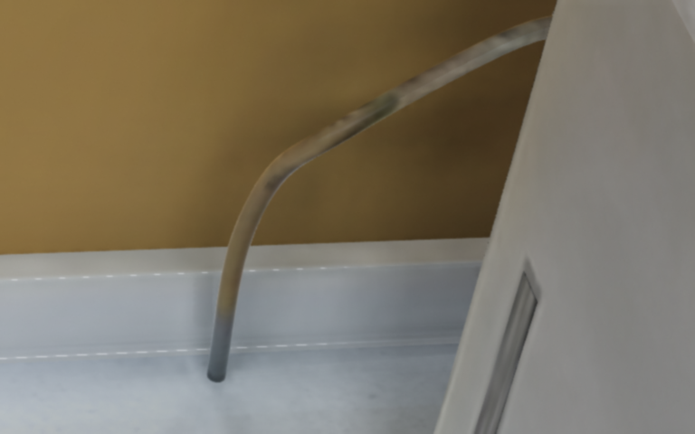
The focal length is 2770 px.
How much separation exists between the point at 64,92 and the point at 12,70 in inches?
1.03

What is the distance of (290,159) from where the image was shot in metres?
1.094

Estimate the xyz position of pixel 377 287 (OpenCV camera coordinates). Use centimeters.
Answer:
(1.4, 3.1, 124.0)

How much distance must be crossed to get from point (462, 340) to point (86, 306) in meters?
0.212

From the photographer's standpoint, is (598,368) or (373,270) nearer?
(598,368)

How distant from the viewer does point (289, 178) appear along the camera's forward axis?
3.941 ft

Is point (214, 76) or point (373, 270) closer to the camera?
point (214, 76)

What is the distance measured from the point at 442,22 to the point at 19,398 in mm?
247

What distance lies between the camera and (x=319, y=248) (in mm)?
1232

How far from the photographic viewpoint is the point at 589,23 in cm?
92.7

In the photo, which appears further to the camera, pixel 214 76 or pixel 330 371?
pixel 330 371

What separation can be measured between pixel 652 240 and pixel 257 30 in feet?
0.966

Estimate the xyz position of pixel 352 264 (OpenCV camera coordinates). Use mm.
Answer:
(2, 21, 1228)

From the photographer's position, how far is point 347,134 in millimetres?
1083

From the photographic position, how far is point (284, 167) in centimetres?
109.9

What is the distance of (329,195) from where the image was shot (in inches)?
47.81

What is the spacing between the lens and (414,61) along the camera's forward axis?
1168 mm
